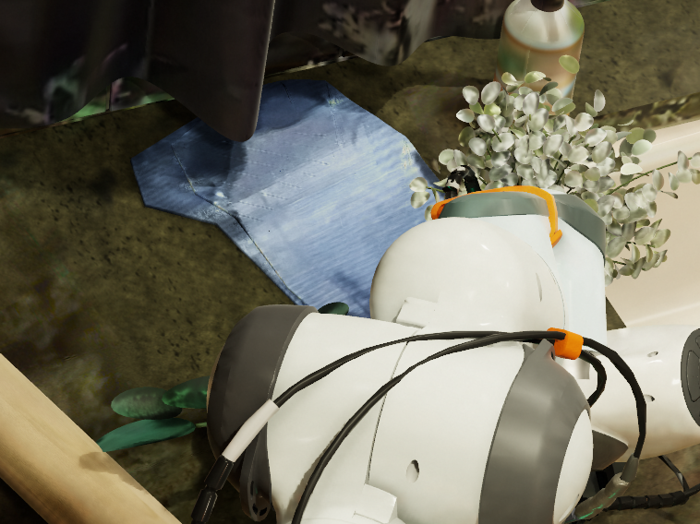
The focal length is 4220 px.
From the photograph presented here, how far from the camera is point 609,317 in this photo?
3171mm

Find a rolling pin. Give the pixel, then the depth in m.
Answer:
[80,503], 2.917 m

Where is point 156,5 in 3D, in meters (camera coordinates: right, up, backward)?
(-0.146, 0.194, -3.181)

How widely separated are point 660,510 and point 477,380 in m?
0.743

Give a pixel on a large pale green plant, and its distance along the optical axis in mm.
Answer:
(525, 108), 2969 mm

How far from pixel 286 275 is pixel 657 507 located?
0.382 m

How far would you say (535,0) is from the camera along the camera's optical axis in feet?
10.564

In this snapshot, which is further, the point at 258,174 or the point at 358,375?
the point at 258,174

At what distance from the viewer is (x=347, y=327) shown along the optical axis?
234.8cm

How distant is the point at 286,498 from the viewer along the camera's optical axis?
7.652 ft

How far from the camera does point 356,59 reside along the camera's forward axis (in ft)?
10.987

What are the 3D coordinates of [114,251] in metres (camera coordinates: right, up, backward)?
(-0.177, 0.008, -3.172)

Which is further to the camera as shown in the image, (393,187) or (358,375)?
(393,187)

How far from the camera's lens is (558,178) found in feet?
9.966

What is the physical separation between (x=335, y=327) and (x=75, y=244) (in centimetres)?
84.9

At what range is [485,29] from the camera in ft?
10.795

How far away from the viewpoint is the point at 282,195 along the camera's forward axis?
322.1 centimetres

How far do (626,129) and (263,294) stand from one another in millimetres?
371

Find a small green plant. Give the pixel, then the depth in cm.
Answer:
(126,403), 291.4 cm

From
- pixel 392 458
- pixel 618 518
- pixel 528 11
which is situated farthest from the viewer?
pixel 528 11
